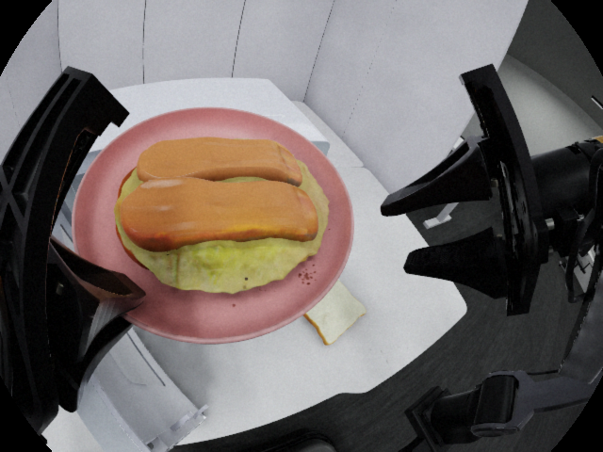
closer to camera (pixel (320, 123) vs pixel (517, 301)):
pixel (517, 301)
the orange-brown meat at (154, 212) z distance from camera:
12 cm
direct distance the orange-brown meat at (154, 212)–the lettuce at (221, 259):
5 cm
